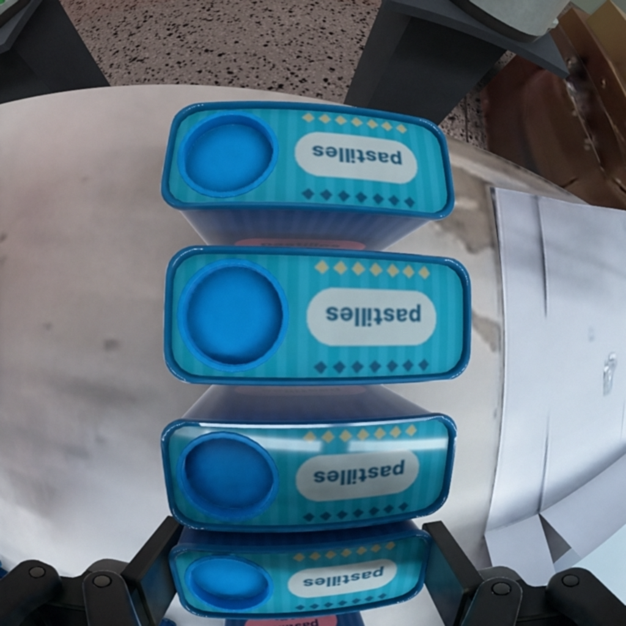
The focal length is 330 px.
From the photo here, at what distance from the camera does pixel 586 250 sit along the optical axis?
20.1 cm

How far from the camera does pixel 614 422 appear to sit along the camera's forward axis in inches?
8.03

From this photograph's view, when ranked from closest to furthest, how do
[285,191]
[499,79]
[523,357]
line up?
[285,191], [523,357], [499,79]

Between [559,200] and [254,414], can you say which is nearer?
[254,414]

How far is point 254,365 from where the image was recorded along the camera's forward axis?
7.8 centimetres

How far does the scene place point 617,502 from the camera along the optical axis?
159 mm

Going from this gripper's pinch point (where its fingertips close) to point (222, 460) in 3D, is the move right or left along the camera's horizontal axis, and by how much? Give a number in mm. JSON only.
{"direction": "left", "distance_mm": 22}

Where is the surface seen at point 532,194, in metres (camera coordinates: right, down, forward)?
(0.164, -0.088, 0.194)

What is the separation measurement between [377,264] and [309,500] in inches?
2.61

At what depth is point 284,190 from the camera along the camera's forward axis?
8.0cm

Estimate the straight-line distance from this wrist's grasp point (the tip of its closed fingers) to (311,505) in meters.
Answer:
0.04

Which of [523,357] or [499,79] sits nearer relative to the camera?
[523,357]

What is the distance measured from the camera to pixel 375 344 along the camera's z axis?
8.2 centimetres

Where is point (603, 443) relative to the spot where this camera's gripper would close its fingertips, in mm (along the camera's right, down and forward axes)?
(276, 40, 98)

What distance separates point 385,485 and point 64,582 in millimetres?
96

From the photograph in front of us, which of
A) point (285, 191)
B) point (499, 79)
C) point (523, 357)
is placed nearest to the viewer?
point (285, 191)

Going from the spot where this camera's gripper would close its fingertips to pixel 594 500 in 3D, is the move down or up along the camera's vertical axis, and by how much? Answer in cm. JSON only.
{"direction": "down", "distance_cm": 8.1}

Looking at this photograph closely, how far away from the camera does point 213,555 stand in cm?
7.3

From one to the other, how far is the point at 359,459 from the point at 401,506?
0.02m

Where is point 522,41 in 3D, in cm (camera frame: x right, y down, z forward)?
(21.7, -28.1, 20.2)

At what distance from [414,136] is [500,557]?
274 mm

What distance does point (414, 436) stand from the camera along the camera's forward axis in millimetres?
84

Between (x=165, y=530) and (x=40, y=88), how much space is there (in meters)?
0.56

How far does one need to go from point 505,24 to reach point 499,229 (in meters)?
0.23

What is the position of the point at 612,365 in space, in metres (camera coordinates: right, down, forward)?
(0.271, 0.048, 0.203)

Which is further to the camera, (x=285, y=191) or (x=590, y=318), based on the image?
(x=590, y=318)

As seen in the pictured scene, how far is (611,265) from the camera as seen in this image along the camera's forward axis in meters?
0.21
